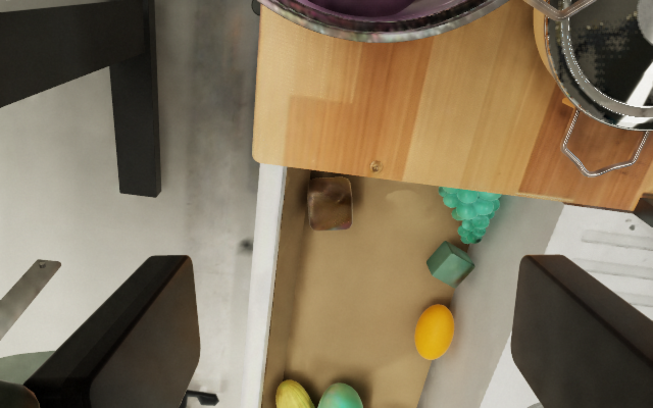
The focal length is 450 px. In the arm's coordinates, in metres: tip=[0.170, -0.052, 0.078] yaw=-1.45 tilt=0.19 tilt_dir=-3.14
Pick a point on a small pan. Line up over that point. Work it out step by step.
Small pan: pixel (638, 149)
Where the gripper would land: (344, 108)
Error right in the image ~ 0.126 m
Error up in the image ~ -0.011 m
Image right, in the arm's axes = (cos(yaw), sin(yaw)) = (cos(-1.45), sin(-1.45)) = (0.121, -0.993)
Image up, in the arm's axes = (-sin(yaw), cos(yaw)) = (0.993, 0.121)
Move = error right * image right + error up * image up = 0.126 * (0.121, -0.993) + (-0.011) * (0.993, 0.121) = (0.004, -0.126) m
Target = tip + move = (0.170, -0.052) + (0.004, -0.126) = (0.174, -0.178) m
Length of the move = sqrt(0.004**2 + (-0.126)**2) = 0.126 m
Lined up already (within 0.02 m)? 0.126 >= 0.02, so no
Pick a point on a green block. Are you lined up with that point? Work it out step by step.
Green block: pixel (451, 258)
Where the gripper would land: (344, 108)
Error right in the image ~ 0.083 m
Error up in the image ~ -0.133 m
Image right, in the arm's axes = (cos(yaw), sin(yaw)) = (cos(-1.45), sin(-1.45)) = (0.121, -0.993)
Image up, in the arm's axes = (-sin(yaw), cos(yaw)) = (0.993, 0.121)
Move = error right * image right + error up * image up = 0.083 * (0.121, -0.993) + (-0.133) * (0.993, 0.121) = (-0.122, -0.099) m
Target = tip + move = (0.170, -0.052) + (-0.122, -0.099) = (0.048, -0.151) m
Length of the move = sqrt((-0.122)**2 + (-0.099)**2) = 0.157 m
Lined up (within 0.02 m)? 0.157 >= 0.02, so no
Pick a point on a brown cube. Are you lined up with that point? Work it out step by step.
Brown cube: pixel (328, 195)
Where the gripper would land: (344, 108)
Error right in the image ~ -0.009 m
Error up in the image ~ -0.072 m
Image right, in the arm's axes = (cos(yaw), sin(yaw)) = (cos(-1.45), sin(-1.45)) = (0.121, -0.993)
Image up, in the arm's axes = (-sin(yaw), cos(yaw)) = (0.993, 0.121)
Move = error right * image right + error up * image up = -0.009 * (0.121, -0.993) + (-0.072) * (0.993, 0.121) = (-0.073, 0.000) m
Target = tip + move = (0.170, -0.052) + (-0.073, 0.000) = (0.097, -0.052) m
Length of the move = sqrt((-0.073)**2 + 0.000**2) = 0.073 m
Lined up (within 0.02 m)? 0.073 >= 0.02, so no
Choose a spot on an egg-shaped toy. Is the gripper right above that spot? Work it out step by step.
Egg-shaped toy: pixel (432, 344)
Where the gripper would land: (344, 108)
Error right in the image ~ 0.073 m
Error up in the image ~ -0.205 m
Image right, in the arm's axes = (cos(yaw), sin(yaw)) = (cos(-1.45), sin(-1.45)) = (0.121, -0.993)
Image up, in the arm's axes = (-sin(yaw), cos(yaw)) = (0.993, 0.121)
Move = error right * image right + error up * image up = 0.073 * (0.121, -0.993) + (-0.205) * (0.993, 0.121) = (-0.195, -0.097) m
Target = tip + move = (0.170, -0.052) + (-0.195, -0.097) = (-0.025, -0.149) m
Length of the move = sqrt((-0.195)**2 + (-0.097)**2) = 0.218 m
Lined up (within 0.02 m)? 0.218 >= 0.02, so no
